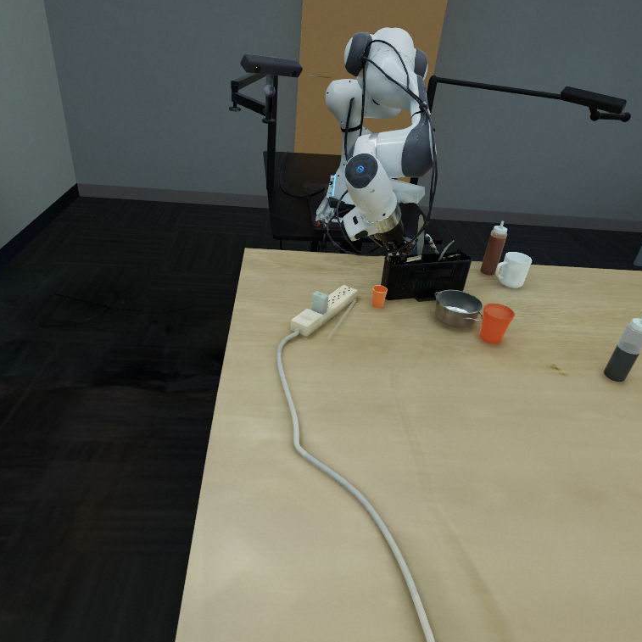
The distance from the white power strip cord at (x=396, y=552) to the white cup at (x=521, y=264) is 102.9 centimeters.
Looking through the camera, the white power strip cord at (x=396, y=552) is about 73.2 centimeters away.
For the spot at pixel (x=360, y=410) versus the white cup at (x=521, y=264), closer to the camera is the spot at pixel (x=360, y=410).
